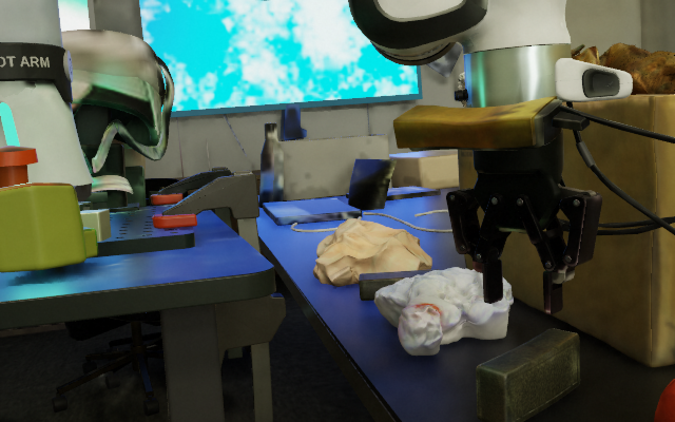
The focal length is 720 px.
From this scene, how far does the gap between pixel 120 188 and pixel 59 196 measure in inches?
12.18

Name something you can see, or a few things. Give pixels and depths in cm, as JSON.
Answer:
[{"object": "duster", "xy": [526, 368], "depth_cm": 61.1}, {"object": "bottle", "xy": [271, 146], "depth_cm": 226.7}, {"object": "vr headset", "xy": [112, 56], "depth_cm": 89.8}]

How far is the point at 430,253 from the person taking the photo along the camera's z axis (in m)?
1.372

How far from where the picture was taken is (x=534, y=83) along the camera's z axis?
0.570 meters

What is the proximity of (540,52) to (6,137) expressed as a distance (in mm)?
479

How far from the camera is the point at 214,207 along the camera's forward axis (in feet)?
2.282

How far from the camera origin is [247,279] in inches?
20.29

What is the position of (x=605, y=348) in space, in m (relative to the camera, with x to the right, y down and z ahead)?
(0.292, 0.150, 0.785)

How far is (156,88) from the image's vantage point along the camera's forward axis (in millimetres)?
923

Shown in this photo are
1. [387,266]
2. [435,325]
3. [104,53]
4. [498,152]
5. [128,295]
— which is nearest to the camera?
[128,295]

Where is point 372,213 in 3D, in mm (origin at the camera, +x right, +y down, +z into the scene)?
(95, 7, 1948)

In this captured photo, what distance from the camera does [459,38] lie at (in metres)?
0.595

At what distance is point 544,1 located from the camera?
1.856 ft

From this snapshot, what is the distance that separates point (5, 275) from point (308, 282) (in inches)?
26.56

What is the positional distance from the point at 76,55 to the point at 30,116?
0.223 metres

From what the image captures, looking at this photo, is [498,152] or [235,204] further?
[235,204]

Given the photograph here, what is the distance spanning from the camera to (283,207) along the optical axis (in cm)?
207.3

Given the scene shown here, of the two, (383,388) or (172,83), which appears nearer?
(383,388)
